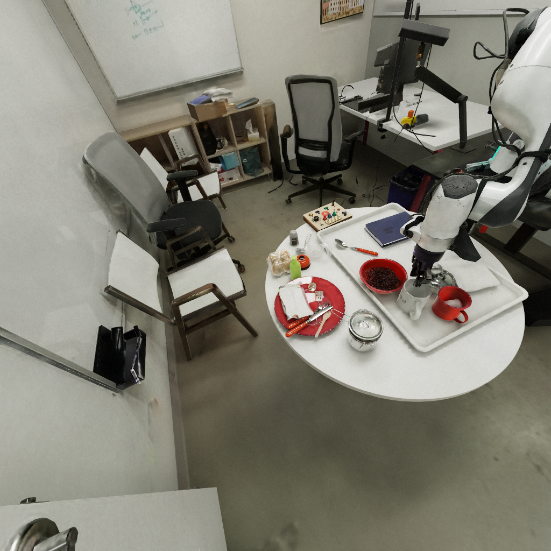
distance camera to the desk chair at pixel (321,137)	202.7 cm
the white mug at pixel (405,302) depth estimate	80.0 cm
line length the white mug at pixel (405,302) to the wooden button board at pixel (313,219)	58.5 cm
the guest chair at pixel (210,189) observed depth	226.7 cm
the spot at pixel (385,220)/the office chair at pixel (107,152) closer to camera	the spot at pixel (385,220)
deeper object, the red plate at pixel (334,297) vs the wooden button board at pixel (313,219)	the wooden button board
